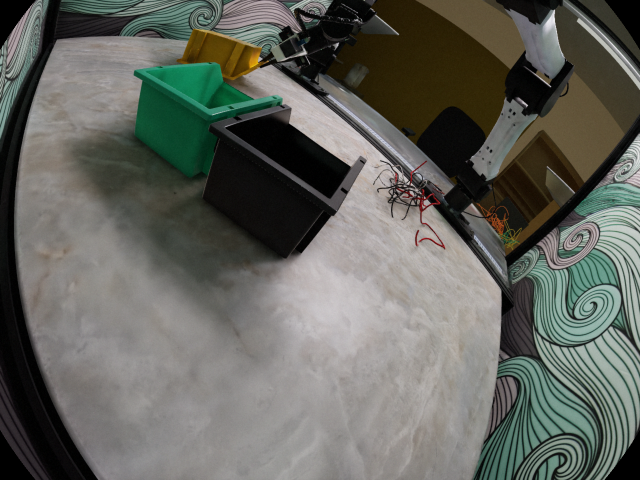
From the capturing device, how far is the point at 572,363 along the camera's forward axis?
220 millimetres

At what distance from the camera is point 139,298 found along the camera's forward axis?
141 mm

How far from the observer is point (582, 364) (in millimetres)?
200

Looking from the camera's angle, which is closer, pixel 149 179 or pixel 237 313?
pixel 237 313

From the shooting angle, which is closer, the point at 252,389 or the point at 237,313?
the point at 252,389

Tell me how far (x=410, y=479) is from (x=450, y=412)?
0.096 m

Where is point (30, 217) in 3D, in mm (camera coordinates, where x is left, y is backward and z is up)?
(231, -109, 18)

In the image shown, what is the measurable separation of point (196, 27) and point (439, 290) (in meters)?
1.000

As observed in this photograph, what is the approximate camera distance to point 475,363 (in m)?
0.286

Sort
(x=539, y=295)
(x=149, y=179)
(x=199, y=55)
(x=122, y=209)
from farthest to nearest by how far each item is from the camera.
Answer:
(x=539, y=295)
(x=199, y=55)
(x=149, y=179)
(x=122, y=209)

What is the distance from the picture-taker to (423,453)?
164 mm

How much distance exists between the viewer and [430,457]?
163 millimetres

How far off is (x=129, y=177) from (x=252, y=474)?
25.8 centimetres

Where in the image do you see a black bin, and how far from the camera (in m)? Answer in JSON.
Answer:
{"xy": [285, 203], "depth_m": 0.199}

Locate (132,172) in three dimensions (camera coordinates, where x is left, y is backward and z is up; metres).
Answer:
(0.181, -0.196, 0.065)

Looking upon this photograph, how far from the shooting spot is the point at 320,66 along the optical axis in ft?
2.296

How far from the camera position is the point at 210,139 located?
0.713 ft

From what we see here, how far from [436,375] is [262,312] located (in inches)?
8.01
